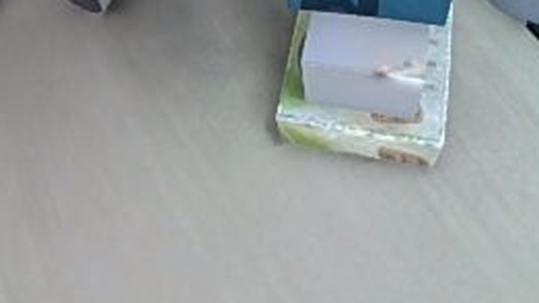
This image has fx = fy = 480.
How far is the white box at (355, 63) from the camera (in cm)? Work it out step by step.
True size ≈ 6.2 cm
Edge pixels: (302, 57), (427, 72)
Apparent size = √((427 − 302)² + (72 − 57)²) = 126 px
Distance from the camera = focal length × true size ÷ apparent size = 480 × 6.2 ÷ 126 = 23.6 cm
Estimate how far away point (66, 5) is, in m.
0.396
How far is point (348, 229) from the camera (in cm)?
27.1
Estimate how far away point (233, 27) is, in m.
0.348
